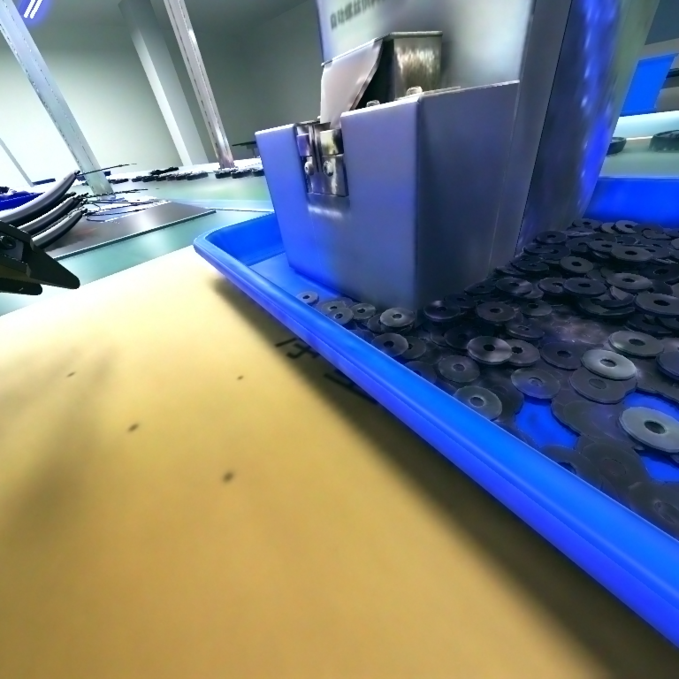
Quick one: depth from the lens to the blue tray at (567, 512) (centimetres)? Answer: Approximately 4.6 cm.
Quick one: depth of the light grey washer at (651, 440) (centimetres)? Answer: Approximately 7.8 cm.
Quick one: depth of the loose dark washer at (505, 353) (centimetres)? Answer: Approximately 10.4 cm.
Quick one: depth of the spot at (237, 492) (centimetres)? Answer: Approximately 9.2 cm.
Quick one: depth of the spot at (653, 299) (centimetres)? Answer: Approximately 10.8 cm.
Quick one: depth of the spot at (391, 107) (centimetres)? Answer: Approximately 9.2 cm.
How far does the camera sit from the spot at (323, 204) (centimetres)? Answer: Approximately 14.7 cm.
